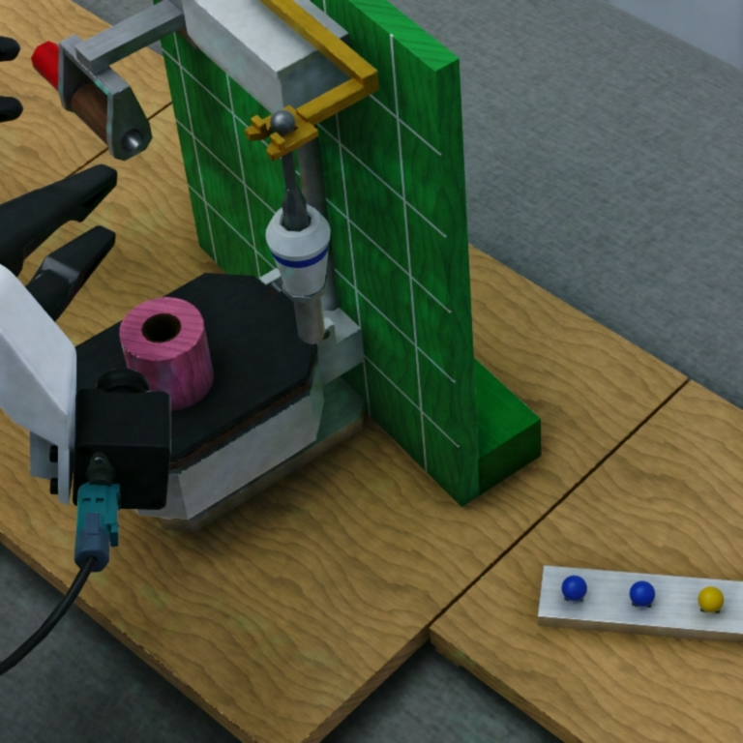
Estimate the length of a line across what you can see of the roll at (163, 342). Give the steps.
Real span ≈ 4.3 cm
Opposite edges: (153, 299), (181, 409)
Span in the image = √((181 − 153)² + (409 − 299)²) = 114 px
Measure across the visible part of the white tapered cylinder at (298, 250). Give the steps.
Real span ≈ 2.0 cm
Opposite edges: (270, 250), (327, 250)
Span in the image = 327 − 270 = 57 px
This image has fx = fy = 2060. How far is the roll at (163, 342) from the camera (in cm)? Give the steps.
Depth = focal length × real span / span in the image = 2060 × 4.3 / 114 = 77.7 cm
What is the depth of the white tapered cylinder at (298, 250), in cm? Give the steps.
Depth = focal length × real span / span in the image = 2060 × 2.0 / 57 = 72.3 cm
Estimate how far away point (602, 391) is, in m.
0.869
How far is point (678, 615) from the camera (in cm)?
78.5
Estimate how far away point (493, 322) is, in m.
0.899
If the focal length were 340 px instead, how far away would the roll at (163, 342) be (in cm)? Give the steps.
Depth = focal length × real span / span in the image = 340 × 4.3 / 114 = 12.8 cm
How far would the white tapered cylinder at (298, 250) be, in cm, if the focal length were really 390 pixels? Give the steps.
Depth = focal length × real span / span in the image = 390 × 2.0 / 57 = 13.7 cm
